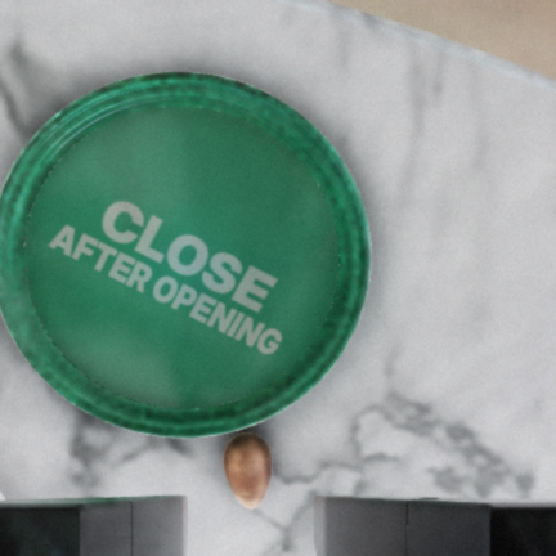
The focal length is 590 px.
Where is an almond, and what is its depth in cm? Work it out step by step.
Position in the image: (243, 465)
Edges: (224, 471), (272, 471)
Size in the image = 272 - 224 = 48 px
Actual size ≈ 1.3 cm
Depth = focal length * actual size / size in the image = 590 * 1.3 / 48 = 16.0 cm
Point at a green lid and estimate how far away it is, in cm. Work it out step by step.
Position in the image: (233, 254)
Edges: (180, 72), (180, 437)
Size in the image = 437 - 72 = 365 px
Actual size ≈ 8.6 cm
Depth = focal length * actual size / size in the image = 590 * 8.6 / 365 = 13.9 cm
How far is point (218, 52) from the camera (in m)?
0.129
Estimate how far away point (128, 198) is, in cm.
13.4
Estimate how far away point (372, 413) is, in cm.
15.4
